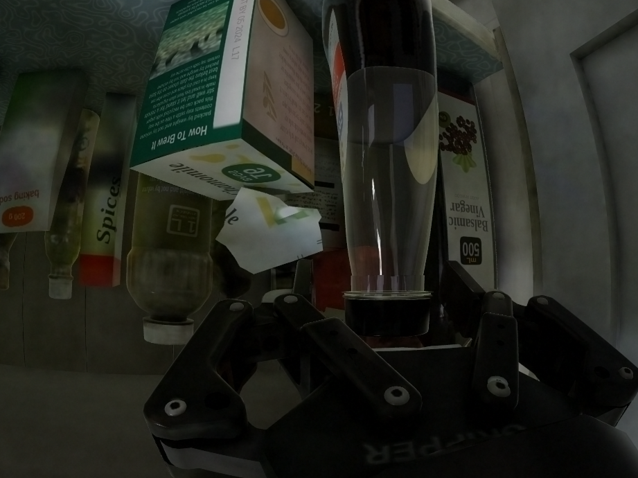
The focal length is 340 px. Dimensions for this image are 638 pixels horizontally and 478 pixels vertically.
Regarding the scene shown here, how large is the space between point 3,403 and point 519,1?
1.549 feet

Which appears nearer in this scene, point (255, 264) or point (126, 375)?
point (255, 264)

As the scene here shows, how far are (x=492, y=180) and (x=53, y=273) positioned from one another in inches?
15.41

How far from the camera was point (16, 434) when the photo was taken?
13.8 centimetres

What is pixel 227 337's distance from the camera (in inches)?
3.73

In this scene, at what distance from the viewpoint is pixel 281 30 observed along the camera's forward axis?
0.535ft

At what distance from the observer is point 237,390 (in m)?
0.103

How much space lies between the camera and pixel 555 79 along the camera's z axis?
0.453 ft

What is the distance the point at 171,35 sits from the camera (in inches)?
6.10

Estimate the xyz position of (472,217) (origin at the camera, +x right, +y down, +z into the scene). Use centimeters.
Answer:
(10.4, -1.5, 21.7)

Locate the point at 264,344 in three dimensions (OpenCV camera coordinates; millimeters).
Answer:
(-18, 36, 112)

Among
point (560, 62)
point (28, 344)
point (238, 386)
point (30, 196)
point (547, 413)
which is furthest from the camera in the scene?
point (28, 344)

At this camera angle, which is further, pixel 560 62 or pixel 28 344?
pixel 28 344

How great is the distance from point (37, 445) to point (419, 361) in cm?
23.1

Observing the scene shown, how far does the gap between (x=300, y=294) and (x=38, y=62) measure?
0.281 m

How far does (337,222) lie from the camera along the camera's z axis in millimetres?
274

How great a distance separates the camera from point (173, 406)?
66 mm
